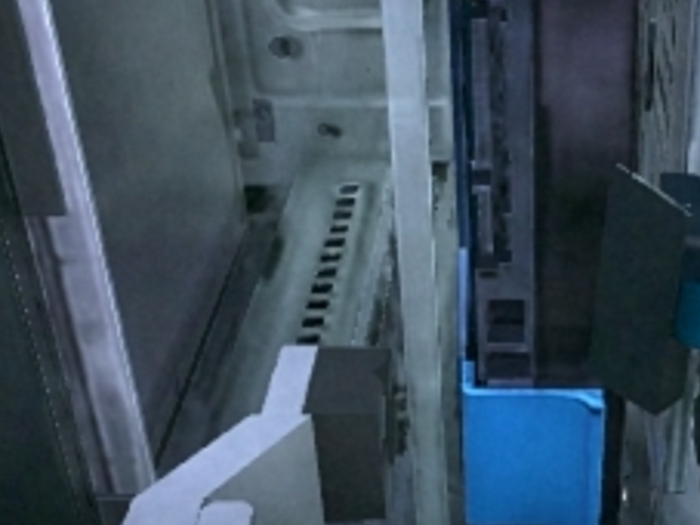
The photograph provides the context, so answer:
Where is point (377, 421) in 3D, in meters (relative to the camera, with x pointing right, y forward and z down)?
(0.004, 0.152, 0.020)

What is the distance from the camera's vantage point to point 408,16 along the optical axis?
147mm

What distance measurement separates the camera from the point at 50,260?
156 mm

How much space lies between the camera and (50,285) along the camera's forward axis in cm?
15.8

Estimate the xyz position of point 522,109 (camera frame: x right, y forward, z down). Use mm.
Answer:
(22, 156, -20)

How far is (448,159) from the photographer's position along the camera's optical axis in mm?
326

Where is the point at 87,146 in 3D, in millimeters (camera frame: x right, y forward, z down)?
(-45, 224, -20)

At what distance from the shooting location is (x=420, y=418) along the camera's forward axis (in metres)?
0.179

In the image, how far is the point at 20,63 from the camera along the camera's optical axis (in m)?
0.141

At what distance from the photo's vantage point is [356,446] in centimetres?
15.5

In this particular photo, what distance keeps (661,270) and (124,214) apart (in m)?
0.137

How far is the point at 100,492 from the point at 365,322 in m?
0.098

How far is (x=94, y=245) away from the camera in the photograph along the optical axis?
154mm

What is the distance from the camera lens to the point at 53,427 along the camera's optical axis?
16.2 cm

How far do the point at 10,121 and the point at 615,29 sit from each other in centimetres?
7.2
